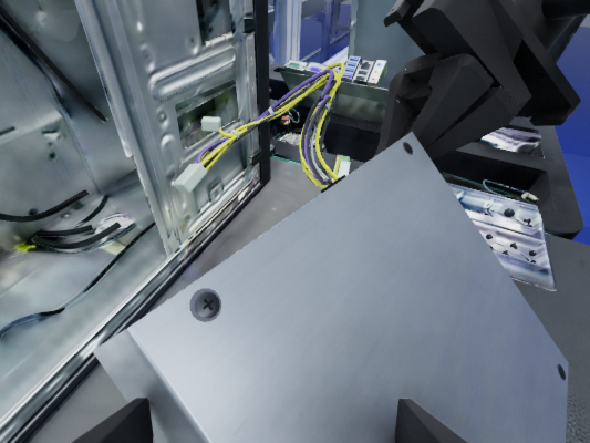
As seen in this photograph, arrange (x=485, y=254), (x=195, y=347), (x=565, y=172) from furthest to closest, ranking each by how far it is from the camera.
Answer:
1. (x=565, y=172)
2. (x=485, y=254)
3. (x=195, y=347)

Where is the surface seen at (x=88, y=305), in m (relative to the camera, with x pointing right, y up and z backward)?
(-0.162, -0.065, -0.239)

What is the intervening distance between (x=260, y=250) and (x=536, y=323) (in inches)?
6.07

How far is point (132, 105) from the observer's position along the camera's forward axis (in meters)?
0.19

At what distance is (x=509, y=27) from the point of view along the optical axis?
0.489ft

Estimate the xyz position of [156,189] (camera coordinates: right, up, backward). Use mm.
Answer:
(-106, 24, -235)

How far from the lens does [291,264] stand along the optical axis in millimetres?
84

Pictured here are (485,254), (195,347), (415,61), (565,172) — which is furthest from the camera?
(565,172)

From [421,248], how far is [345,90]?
41.0cm

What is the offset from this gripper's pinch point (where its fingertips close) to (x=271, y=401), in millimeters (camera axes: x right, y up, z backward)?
(0, 12, 13)

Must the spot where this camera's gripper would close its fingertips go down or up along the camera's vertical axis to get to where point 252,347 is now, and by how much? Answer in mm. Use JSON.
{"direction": "up", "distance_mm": 23}

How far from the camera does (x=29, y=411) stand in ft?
0.59

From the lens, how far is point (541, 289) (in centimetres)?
28.1

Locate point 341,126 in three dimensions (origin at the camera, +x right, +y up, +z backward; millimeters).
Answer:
(77, 159, -529)

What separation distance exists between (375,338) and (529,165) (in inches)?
18.96

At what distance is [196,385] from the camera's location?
0.197 ft

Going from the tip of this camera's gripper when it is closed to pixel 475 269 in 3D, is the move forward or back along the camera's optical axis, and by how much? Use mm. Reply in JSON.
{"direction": "forward", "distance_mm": 61}

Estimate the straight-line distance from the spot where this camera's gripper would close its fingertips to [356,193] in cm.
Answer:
7.4

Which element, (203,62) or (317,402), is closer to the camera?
(317,402)

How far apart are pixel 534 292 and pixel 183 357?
1.041 feet

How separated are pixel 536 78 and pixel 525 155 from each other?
0.37 meters

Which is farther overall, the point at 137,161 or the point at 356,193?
the point at 137,161

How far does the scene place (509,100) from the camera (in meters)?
0.16

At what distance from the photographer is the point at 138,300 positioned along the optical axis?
0.24m

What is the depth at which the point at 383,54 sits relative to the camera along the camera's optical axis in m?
0.60

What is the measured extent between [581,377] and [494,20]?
242 millimetres
